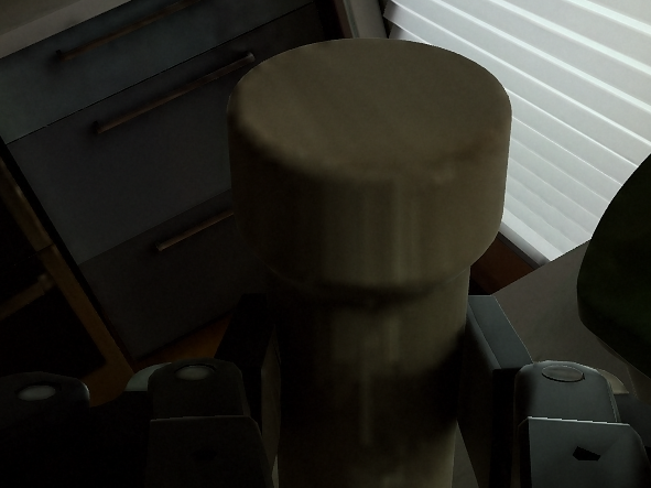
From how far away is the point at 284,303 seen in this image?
0.131m

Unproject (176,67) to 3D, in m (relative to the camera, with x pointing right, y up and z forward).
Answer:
(-0.288, 0.341, 1.694)

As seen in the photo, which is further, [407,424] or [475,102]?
[407,424]

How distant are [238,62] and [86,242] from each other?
1.592ft

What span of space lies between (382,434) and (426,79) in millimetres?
56

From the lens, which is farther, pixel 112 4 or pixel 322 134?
pixel 112 4

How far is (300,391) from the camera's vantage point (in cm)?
13.9

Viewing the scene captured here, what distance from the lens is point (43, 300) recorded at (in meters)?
1.733

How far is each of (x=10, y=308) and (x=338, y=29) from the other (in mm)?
861

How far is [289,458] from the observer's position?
15.4 centimetres

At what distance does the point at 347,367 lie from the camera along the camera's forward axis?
13.1cm

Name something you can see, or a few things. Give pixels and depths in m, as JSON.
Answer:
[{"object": "wooden rod", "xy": [375, 367], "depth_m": 0.130}, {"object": "drawer", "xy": [140, 133], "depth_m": 1.730}]

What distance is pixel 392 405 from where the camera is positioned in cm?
13.6

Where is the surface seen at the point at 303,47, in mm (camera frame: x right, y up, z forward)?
(-3, 30, 133)

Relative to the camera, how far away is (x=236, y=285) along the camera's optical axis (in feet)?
6.616

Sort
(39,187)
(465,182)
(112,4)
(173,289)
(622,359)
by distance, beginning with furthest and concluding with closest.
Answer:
(173,289), (39,187), (112,4), (622,359), (465,182)

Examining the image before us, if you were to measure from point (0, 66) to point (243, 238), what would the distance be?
156.8cm

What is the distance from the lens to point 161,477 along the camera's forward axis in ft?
0.251
